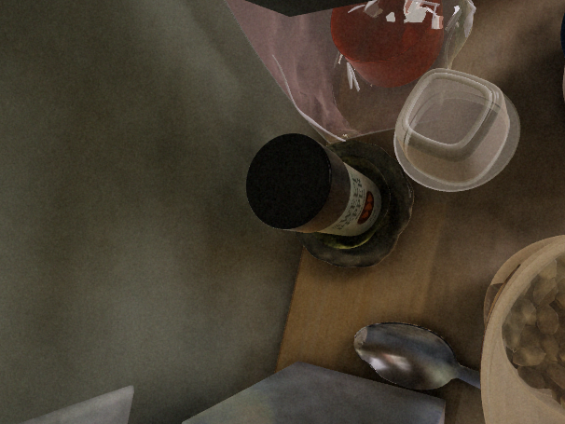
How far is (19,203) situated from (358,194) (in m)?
0.163

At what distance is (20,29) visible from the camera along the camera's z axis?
4.88 inches

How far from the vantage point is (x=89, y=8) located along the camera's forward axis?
0.468 feet

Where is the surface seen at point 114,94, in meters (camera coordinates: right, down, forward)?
(-0.071, -0.049, 0.157)

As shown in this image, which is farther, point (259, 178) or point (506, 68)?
point (506, 68)

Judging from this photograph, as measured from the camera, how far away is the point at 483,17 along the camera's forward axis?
0.266 metres

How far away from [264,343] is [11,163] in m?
0.228

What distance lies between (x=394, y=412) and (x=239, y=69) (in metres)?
0.222

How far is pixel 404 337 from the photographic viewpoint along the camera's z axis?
260mm

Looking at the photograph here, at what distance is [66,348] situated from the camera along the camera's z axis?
15.7cm

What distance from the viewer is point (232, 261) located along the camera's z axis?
0.248m

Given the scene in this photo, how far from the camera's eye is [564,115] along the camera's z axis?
9.35 inches

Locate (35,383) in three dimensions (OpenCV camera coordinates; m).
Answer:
(-0.098, 0.068, 0.148)

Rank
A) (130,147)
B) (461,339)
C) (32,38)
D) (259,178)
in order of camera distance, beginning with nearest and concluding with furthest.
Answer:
1. (32,38)
2. (130,147)
3. (259,178)
4. (461,339)

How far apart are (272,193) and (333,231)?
0.188 feet

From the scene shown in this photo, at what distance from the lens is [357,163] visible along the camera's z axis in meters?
0.276

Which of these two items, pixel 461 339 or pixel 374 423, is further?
pixel 461 339
